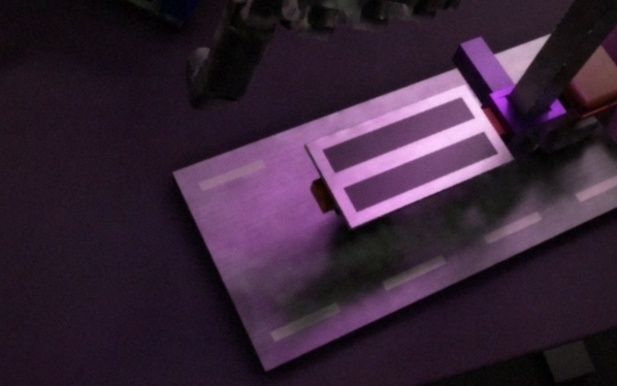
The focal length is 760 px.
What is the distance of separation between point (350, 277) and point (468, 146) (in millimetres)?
86

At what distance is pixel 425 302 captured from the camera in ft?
1.281

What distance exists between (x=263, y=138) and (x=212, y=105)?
0.090m

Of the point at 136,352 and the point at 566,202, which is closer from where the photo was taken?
the point at 136,352

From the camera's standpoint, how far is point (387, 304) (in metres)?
0.377

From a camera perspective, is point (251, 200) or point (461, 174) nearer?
point (461, 174)

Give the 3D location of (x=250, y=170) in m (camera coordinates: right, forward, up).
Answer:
(-0.030, 0.397, 0.012)

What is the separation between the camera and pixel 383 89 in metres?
0.444

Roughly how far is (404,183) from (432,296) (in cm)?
7.4

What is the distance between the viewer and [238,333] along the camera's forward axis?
1.210ft

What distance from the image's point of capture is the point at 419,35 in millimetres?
465

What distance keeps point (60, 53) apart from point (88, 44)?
16 millimetres

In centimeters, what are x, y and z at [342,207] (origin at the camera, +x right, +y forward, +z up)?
(1.5, 34.0, -0.7)

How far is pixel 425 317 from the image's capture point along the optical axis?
0.387 m

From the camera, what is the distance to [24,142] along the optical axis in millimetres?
395

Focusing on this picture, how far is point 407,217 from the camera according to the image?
15.71 inches

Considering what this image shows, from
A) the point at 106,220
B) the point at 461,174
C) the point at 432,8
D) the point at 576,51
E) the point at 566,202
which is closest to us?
the point at 432,8

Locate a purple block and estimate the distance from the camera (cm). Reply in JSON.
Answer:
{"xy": [474, 54], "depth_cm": 39.7}
